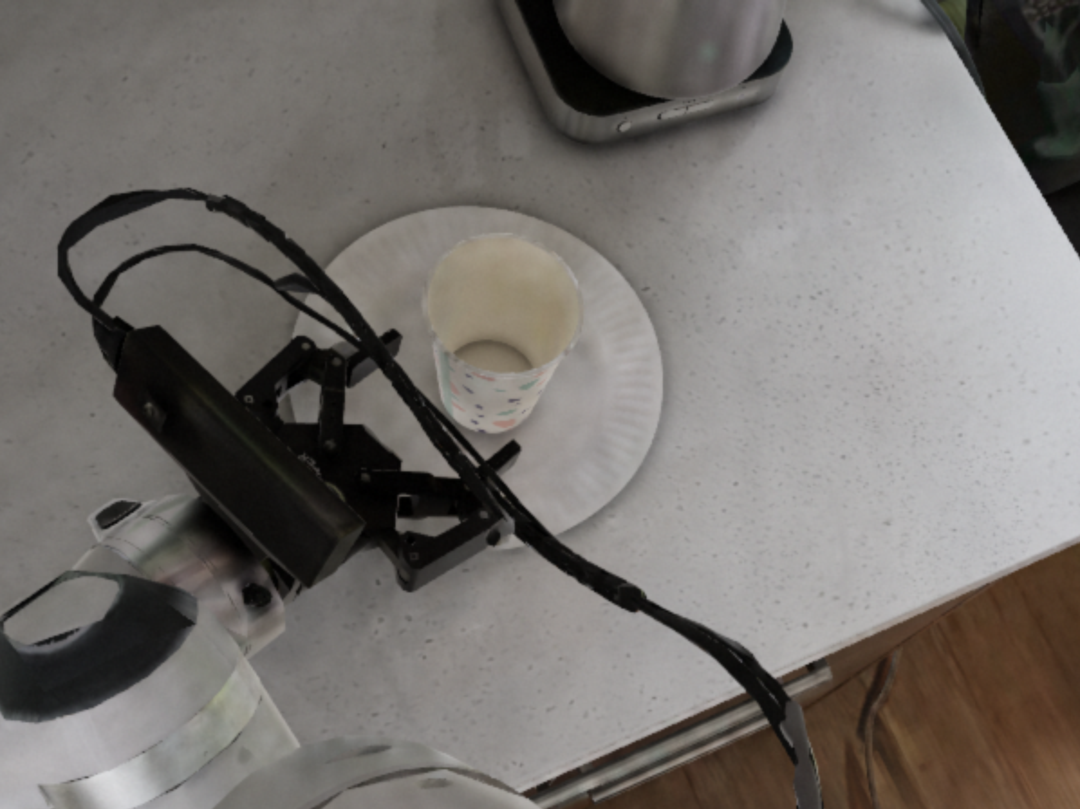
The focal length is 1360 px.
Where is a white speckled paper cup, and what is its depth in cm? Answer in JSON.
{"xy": [483, 365], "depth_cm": 83.8}
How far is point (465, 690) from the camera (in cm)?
77.9
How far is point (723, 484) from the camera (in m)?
0.85
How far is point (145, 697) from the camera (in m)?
0.52
